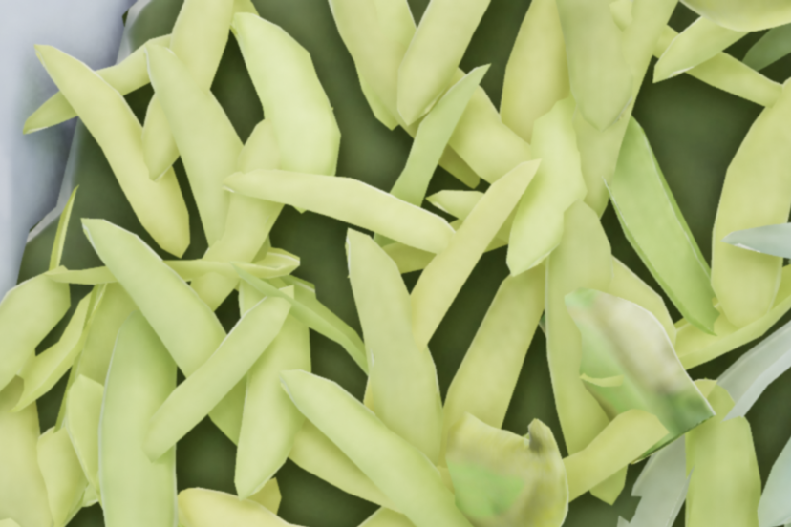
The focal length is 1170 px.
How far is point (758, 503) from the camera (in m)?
0.170
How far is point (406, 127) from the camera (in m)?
0.200
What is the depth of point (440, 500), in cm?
18.0
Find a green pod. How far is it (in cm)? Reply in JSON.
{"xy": [650, 381], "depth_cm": 17.3}
